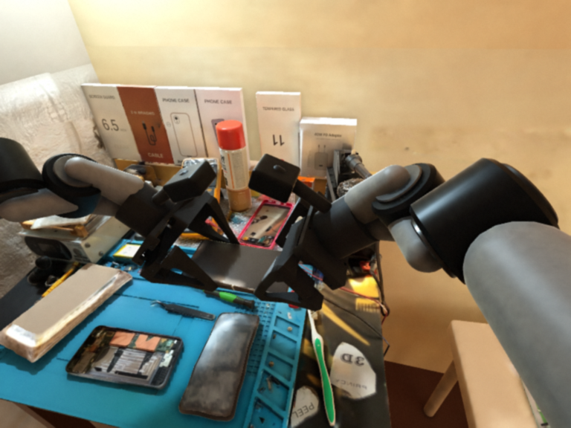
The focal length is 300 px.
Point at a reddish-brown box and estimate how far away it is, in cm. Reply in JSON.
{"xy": [139, 106], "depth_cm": 68.9}
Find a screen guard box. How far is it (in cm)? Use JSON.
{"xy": [120, 131], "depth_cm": 74.5}
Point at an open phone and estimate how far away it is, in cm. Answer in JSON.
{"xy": [120, 360], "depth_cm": 42.9}
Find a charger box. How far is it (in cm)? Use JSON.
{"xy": [317, 140], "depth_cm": 62.8}
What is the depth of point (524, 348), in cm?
11.9
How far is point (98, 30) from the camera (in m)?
0.667
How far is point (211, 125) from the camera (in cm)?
67.9
